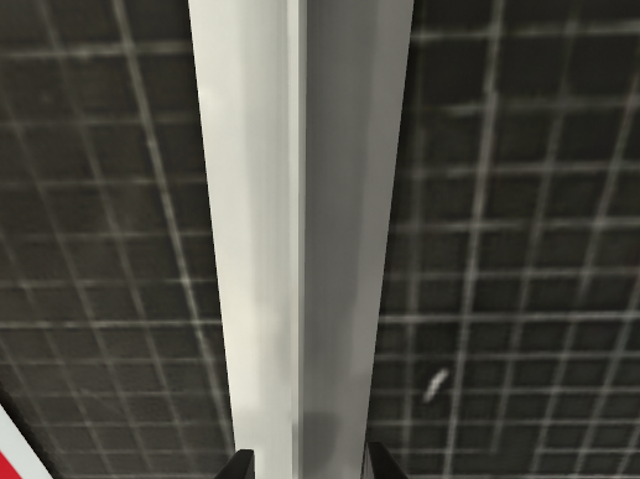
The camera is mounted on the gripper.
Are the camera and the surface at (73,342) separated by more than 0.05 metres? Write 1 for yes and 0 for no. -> 1
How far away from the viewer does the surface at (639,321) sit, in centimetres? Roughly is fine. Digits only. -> 10
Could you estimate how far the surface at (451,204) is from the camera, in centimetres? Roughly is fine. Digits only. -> 9
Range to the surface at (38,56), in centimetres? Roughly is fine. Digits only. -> 8
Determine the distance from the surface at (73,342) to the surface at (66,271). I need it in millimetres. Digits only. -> 18
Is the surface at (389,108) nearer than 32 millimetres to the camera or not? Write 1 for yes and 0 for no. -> 0
